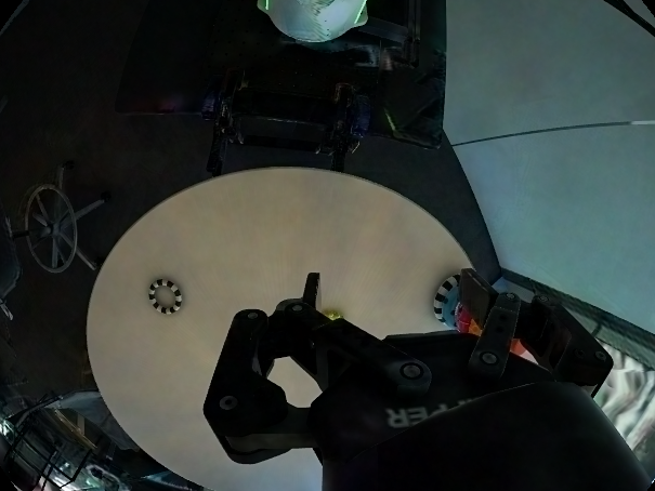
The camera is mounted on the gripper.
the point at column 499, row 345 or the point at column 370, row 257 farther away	The point at column 370, row 257
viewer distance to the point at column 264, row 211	39.7 centimeters
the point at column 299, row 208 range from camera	40.5 centimeters
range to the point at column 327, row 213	41.4 centimeters
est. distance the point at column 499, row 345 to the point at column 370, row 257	36.9 centimeters
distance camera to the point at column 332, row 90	41.0 centimeters
